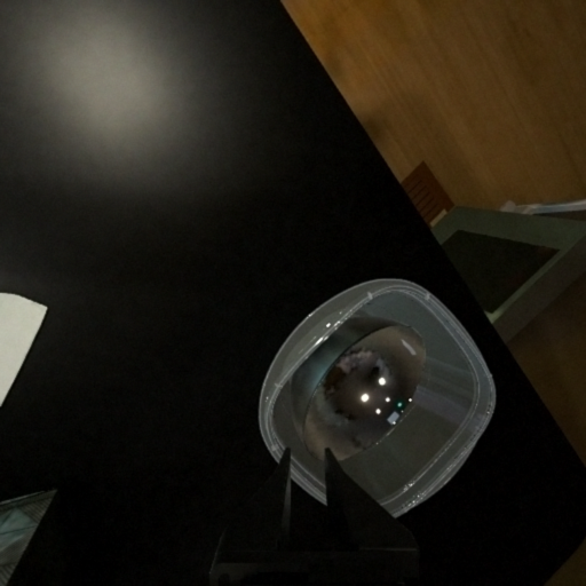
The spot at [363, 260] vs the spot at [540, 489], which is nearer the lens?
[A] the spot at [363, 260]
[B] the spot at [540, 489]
[A] the spot at [363, 260]
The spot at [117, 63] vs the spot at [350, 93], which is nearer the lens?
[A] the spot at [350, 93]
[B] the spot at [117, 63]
[B] the spot at [117, 63]
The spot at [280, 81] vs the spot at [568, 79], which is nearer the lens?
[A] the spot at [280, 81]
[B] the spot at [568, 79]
[A] the spot at [280, 81]
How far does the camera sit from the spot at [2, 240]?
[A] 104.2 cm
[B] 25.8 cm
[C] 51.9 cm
[B] 25.8 cm
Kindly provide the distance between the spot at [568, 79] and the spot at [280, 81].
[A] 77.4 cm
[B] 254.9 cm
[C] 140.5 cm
[C] 140.5 cm
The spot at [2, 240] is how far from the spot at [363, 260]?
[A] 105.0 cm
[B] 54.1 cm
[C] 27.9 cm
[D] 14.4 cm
[C] 27.9 cm
